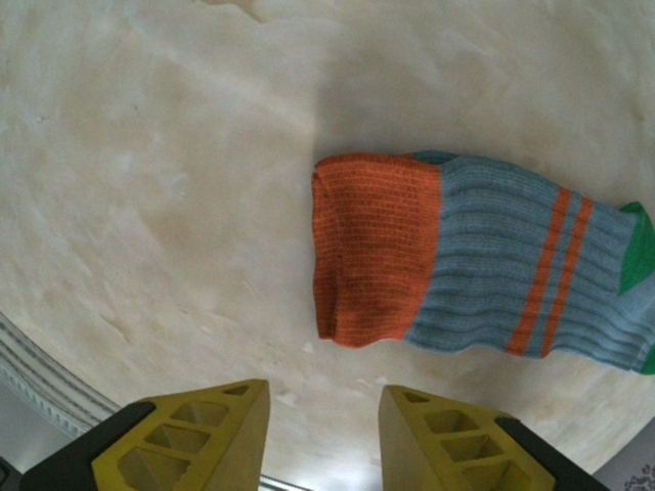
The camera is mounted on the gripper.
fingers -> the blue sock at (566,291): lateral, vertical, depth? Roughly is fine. Right: 12 cm, then up: 0 cm, then forward: 5 cm
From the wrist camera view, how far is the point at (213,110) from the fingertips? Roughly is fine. 12 cm
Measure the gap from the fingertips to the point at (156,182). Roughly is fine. 12 cm
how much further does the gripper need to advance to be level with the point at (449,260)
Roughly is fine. 6 cm
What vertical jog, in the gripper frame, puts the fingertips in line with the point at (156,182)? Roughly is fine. Up: 5 cm
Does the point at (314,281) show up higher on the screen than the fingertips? Yes
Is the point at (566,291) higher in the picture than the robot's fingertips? Yes
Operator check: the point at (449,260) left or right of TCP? Right
